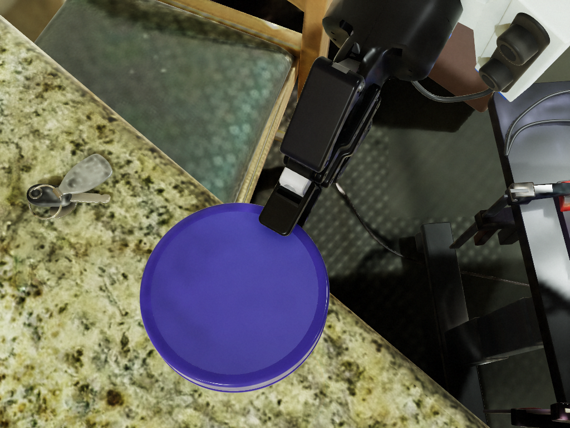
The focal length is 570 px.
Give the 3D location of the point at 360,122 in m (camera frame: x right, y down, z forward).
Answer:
(0.045, -0.054, 0.339)

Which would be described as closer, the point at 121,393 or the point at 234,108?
the point at 121,393

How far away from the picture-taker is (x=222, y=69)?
2.851ft

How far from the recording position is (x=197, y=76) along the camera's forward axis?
85.9 centimetres

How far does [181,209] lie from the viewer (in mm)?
443

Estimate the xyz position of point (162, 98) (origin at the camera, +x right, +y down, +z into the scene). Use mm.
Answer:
(-180, -170, 839)

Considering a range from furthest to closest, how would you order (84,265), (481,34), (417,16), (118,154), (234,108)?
(234,108) → (118,154) → (84,265) → (481,34) → (417,16)

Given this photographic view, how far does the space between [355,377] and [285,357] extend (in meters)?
0.100

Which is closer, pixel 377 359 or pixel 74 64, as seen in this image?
pixel 377 359

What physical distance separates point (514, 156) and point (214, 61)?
0.457m

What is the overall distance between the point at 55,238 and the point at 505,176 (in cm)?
54.2

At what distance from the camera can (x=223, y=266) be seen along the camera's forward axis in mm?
343

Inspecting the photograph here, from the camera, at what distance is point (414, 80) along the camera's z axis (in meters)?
0.364

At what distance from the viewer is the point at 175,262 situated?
0.343m

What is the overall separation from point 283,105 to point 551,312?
51.4cm

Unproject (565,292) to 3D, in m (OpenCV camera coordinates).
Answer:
(0.325, 0.090, 0.657)

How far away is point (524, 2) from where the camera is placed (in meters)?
0.289

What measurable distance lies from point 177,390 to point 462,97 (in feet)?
1.029

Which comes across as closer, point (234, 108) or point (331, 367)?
point (331, 367)

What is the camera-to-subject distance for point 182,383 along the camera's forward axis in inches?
15.74

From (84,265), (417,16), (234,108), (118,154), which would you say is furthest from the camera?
(234,108)

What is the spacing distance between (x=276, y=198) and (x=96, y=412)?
19.8 cm

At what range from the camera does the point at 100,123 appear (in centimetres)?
46.7
